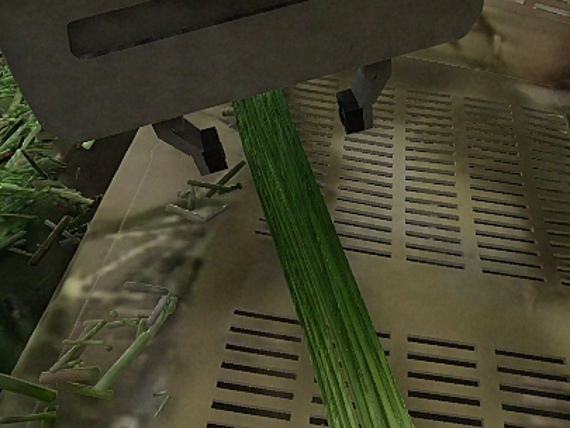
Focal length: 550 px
distance camera to pixel (120, 2)	8.3 in
depth at pixel (251, 152)	13.7 in
pixel (406, 166) range from camera	15.6 in
pixel (504, 401) z-depth	10.7 in
pixel (114, 85) distance to camera	9.2 in
pixel (28, 392) camera depth	8.8 in
point-to-point distance pixel (251, 152)–pixel (114, 85)	4.9 in
